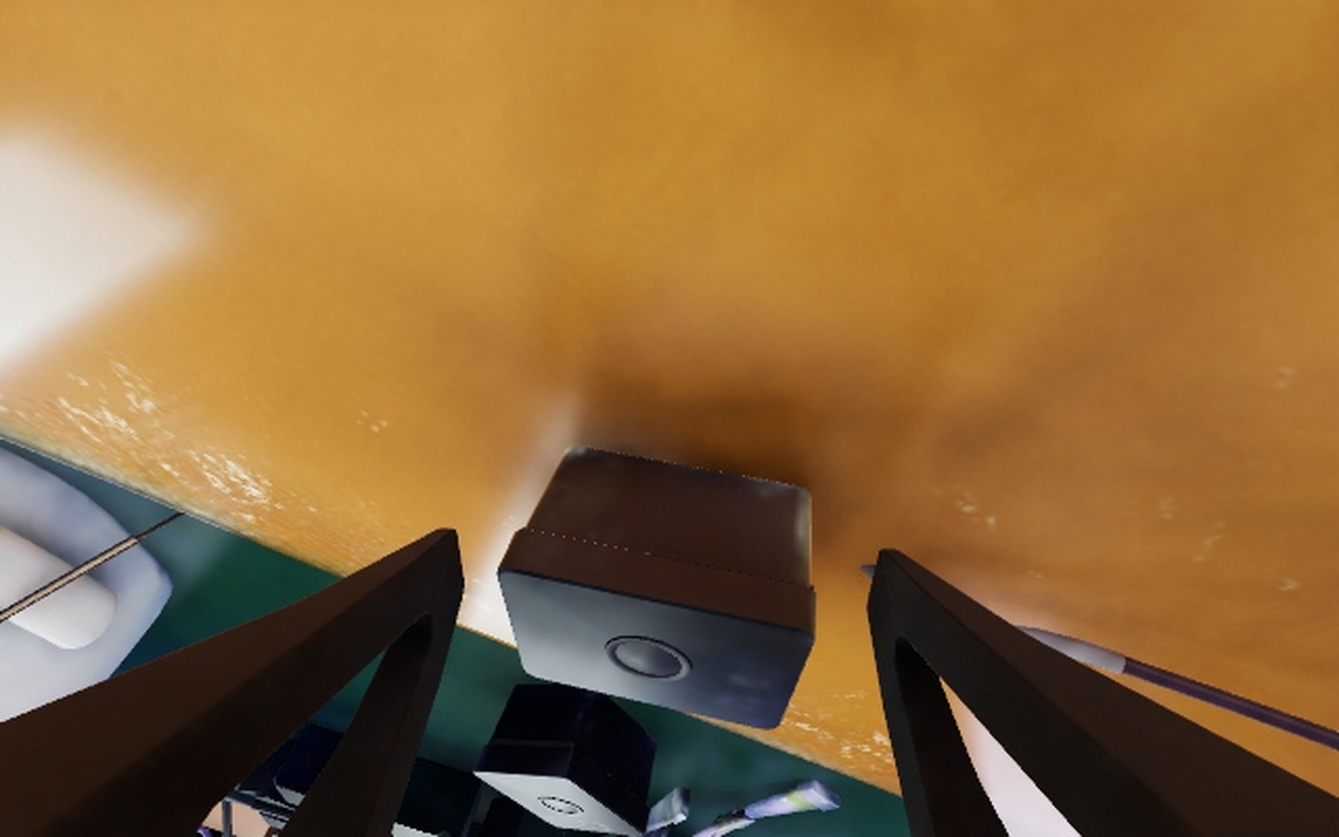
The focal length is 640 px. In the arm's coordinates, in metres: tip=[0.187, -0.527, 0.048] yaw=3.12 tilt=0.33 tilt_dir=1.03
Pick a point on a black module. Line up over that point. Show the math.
Black module: pixel (570, 752)
Spot straight below the gripper: (686, 484)
Error right in the image ≈ -0.027 m
Error up in the image ≈ -0.117 m
Image right, in the arm's axes = (cos(yaw), sin(yaw)) = (cos(3.12), sin(3.12)) = (-1.000, 0.022)
Image up, in the arm's axes = (-sin(yaw), cos(yaw)) = (-0.022, -1.000)
Move = error right × image right + error up × image up = -0.027 × (-1.000, 0.022) + (-0.117) × (-0.022, -1.000) = (0.030, 0.116) m
New position = tip + move = (0.187, -0.527) + (0.030, 0.116) = (0.217, -0.411) m
Distance to move = √(0.030² + 0.116²) = 0.120 m
Lined up already (within 0.02 m)? 0.120 ≥ 0.02, so no
